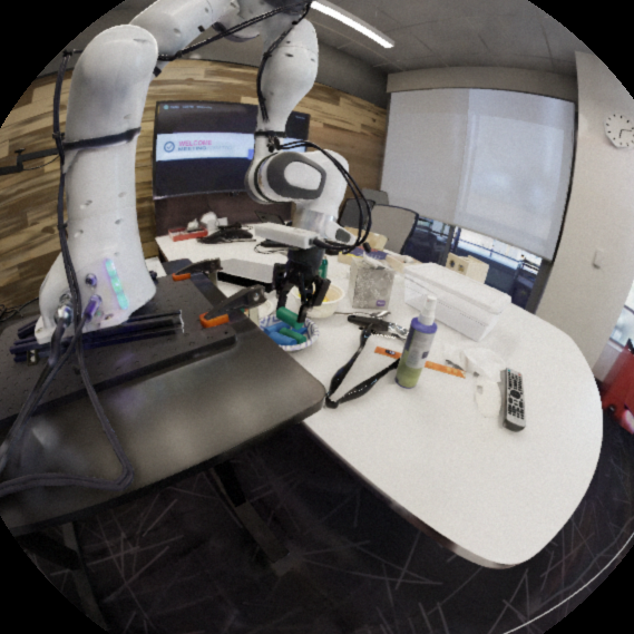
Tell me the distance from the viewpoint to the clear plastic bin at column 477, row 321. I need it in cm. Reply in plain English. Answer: The camera is 62.9 cm from the clear plastic bin at column 477, row 321.
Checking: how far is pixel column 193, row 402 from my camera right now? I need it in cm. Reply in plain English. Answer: Approximately 23.9 cm.
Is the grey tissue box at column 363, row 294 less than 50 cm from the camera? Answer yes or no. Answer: No
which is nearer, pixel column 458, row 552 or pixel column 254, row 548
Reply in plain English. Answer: Pixel column 458, row 552 is in front.
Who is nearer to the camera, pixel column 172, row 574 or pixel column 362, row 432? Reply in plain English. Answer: That's pixel column 362, row 432.
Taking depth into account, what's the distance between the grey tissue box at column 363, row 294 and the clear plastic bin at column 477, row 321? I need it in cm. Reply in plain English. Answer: Looks like 34.1 cm.
